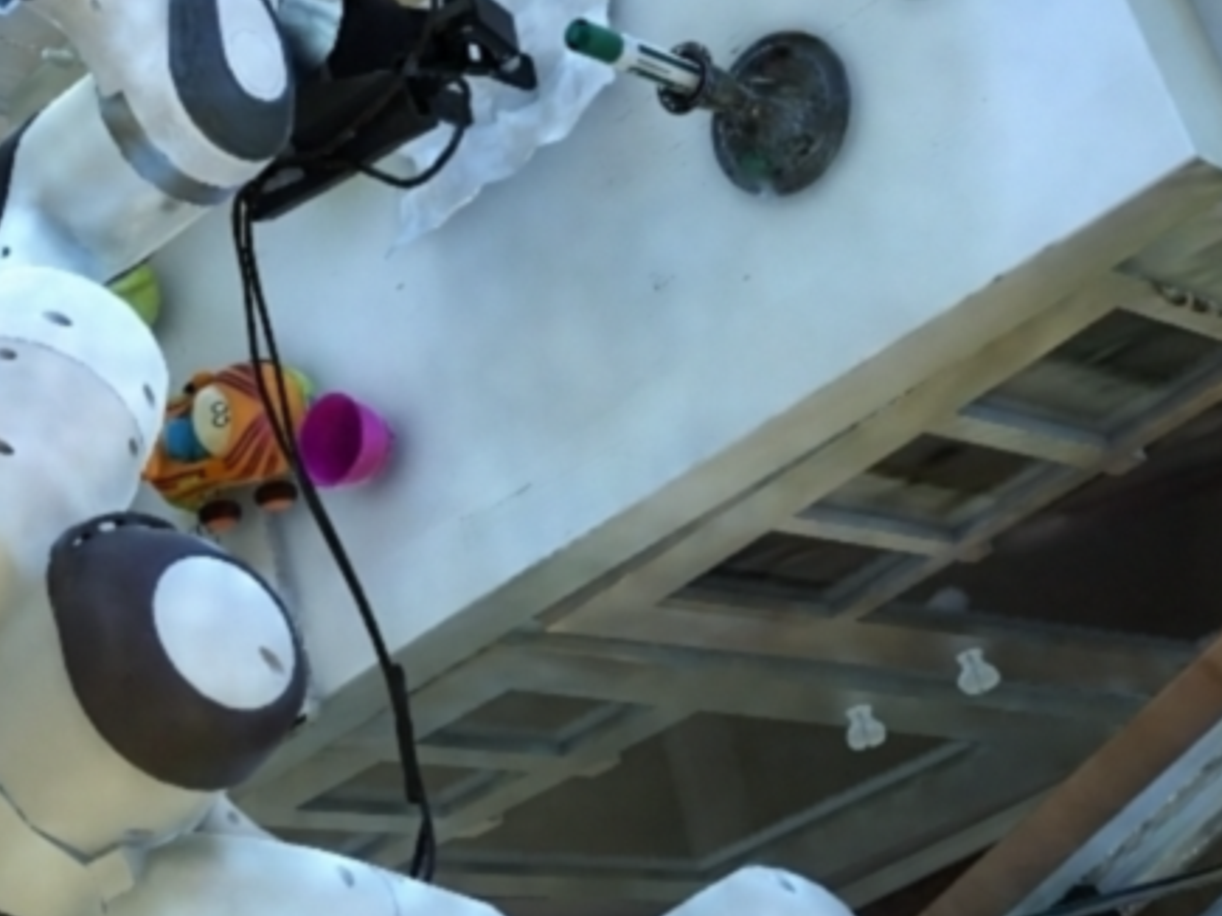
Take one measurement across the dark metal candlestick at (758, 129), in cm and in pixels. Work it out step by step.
True size ≈ 8.9 cm
Edges: (749, 48), (767, 198)
Size in pixels = √((767 − 749)² + (198 − 48)²) = 151 px
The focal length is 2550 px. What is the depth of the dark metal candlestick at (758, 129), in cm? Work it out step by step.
Distance from the camera = focal length × true size / size in pixels = 2550 × 8.9 / 151 = 150.3 cm
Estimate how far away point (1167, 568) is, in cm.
193.6
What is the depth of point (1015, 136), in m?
1.327
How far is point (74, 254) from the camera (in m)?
1.337
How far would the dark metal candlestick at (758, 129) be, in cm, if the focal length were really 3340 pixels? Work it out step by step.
Distance from the camera = focal length × true size / size in pixels = 3340 × 8.9 / 151 = 196.9 cm
